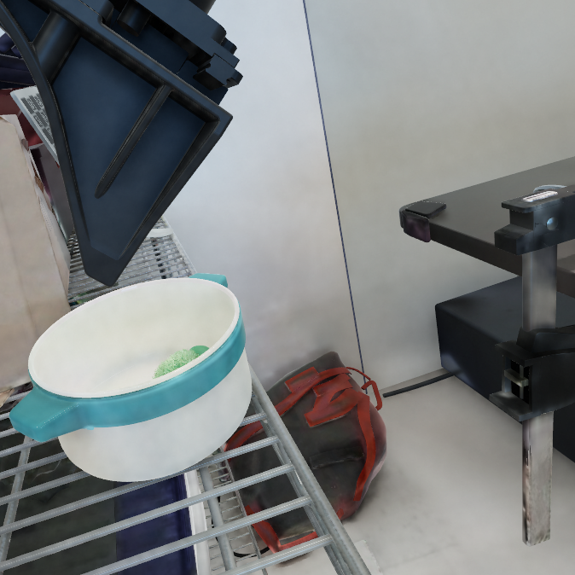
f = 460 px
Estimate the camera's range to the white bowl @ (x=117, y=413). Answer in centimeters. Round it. approx. 21 cm
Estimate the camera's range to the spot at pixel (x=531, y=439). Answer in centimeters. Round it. approx. 35 cm
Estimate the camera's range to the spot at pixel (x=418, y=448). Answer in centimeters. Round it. approx. 121 cm
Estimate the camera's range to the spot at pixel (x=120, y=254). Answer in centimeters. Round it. approx. 17 cm
